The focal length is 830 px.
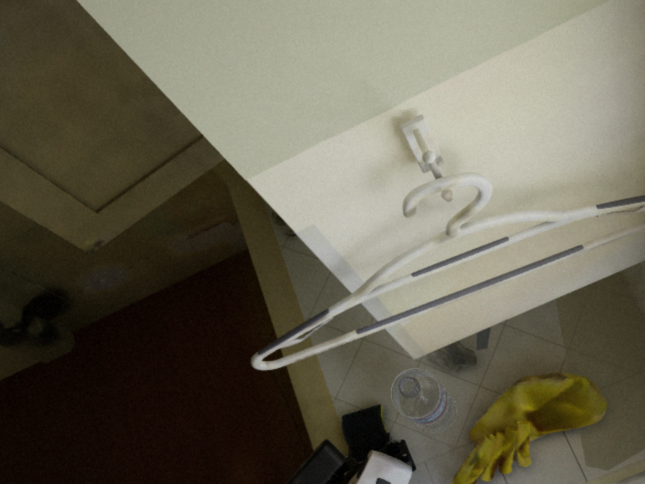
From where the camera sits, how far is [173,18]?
1.406ft

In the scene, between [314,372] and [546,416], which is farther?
[314,372]

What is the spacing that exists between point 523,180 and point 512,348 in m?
0.683

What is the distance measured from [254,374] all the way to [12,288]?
2.470 feet

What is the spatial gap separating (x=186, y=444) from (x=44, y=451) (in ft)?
1.662

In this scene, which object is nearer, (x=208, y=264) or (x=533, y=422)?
(x=533, y=422)

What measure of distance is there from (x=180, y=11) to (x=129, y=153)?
2.412 feet

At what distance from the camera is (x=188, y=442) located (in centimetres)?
247.2

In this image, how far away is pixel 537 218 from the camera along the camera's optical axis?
688 millimetres

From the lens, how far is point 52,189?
1.104 meters

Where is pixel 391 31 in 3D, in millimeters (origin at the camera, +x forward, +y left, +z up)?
(492, -41, 125)

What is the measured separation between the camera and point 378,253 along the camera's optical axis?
2.430 feet

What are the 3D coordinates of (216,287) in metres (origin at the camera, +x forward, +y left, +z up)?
(2.639, 0.340, -0.146)

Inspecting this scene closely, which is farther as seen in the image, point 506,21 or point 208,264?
point 208,264

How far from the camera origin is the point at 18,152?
1.034 metres

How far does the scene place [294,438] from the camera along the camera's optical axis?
2369mm

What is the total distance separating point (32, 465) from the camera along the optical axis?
2.619m
